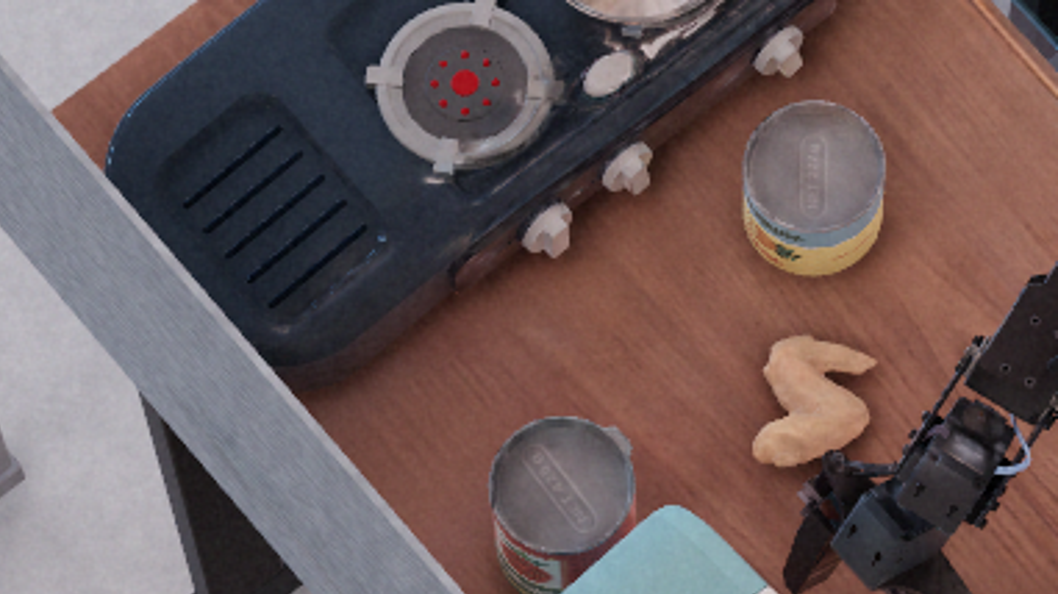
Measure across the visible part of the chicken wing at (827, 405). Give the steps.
Real size ≈ 4.2 cm
Opposite edges: (778, 398), (868, 412)
Size in the image = √((868 - 778)² + (412 - 398)²) = 91 px
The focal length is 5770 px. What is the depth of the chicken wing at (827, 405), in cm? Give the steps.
Depth = focal length × real size / size in the image = 5770 × 4.2 / 91 = 266.3 cm
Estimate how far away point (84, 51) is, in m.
3.48
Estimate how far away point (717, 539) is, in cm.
247.8
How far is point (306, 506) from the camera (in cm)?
259.2
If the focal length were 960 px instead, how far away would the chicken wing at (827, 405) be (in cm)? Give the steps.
Depth = focal length × real size / size in the image = 960 × 4.2 / 91 = 44.3 cm
